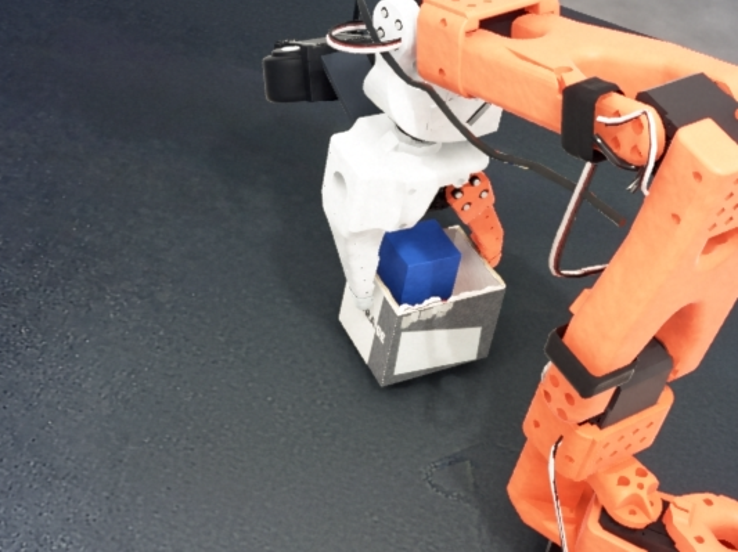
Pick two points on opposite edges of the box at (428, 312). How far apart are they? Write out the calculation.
Physical size ≈ 7.8 cm
Opposite edges: (359, 351), (496, 274)
Size in the image = √((496 − 359)² + (351 − 274)²) = 157 px
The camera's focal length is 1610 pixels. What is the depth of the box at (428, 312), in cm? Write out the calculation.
Depth = focal length × physical size / size in the image = 1610 × 7.8 / 157 = 80.0 cm
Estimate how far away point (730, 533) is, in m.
0.669
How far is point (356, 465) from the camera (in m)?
0.763
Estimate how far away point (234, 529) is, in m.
0.727
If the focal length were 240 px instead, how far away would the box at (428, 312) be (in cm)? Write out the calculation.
Depth = focal length × physical size / size in the image = 240 × 7.8 / 157 = 11.9 cm
